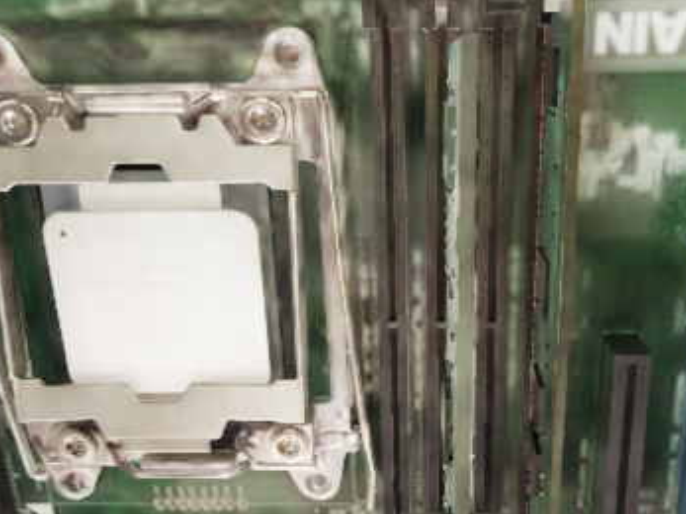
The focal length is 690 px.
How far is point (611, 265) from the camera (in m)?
0.142
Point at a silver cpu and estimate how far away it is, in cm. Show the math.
Position in the image: (143, 261)
Edge pixels: (53, 292), (276, 273)
Apparent size = sqrt((276 - 53)^2 + (292 - 273)^2) = 224 px
Physical size ≈ 4.4 cm
Depth = focal length * physical size / apparent size = 690 * 4.4 / 224 = 13.6 cm
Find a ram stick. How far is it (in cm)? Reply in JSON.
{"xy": [550, 194], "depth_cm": 11.9}
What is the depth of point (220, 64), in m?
0.132
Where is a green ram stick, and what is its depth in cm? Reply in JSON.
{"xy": [467, 84], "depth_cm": 6.4}
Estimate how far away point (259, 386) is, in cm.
13.9
